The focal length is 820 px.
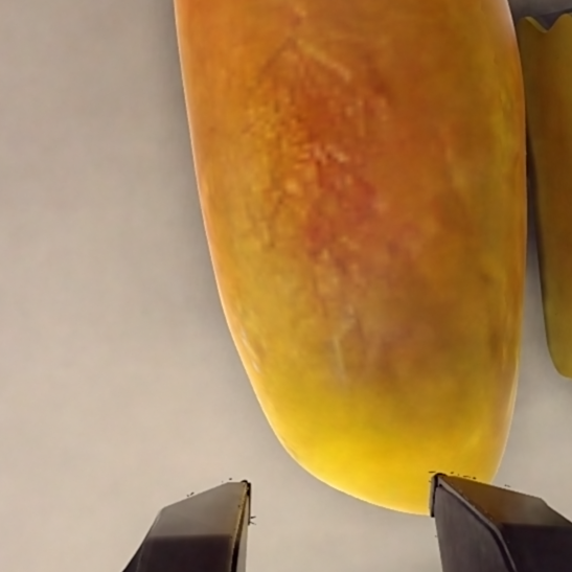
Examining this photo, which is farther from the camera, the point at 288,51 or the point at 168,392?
the point at 168,392

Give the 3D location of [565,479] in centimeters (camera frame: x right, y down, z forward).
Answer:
(6.2, 4.3, 17.7)

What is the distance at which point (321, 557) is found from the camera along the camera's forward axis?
0.594ft

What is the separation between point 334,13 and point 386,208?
27 mm

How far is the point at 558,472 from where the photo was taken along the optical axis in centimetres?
17.6

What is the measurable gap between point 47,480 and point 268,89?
0.104m

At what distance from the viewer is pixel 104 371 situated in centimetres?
16.8

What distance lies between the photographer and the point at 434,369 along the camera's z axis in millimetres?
118

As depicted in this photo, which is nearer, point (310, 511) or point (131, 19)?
point (131, 19)

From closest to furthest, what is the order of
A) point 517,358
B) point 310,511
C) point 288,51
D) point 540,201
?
point 288,51 < point 517,358 < point 540,201 < point 310,511

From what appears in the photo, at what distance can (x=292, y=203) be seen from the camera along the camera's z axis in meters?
0.113

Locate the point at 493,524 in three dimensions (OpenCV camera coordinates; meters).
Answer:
(0.018, 0.021, 0.070)

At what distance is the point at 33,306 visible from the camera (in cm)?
16.3

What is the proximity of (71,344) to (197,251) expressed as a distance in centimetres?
3.2

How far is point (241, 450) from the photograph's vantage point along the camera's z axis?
0.568 ft

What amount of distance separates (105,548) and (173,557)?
0.123 meters

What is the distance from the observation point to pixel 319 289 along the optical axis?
0.116 m

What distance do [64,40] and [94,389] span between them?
6.8cm

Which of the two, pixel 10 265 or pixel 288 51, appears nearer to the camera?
pixel 288 51

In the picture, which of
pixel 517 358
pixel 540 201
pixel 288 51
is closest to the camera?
pixel 288 51

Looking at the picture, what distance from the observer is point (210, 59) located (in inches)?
4.57

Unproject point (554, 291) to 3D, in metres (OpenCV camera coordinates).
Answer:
(0.052, 0.001, 0.154)
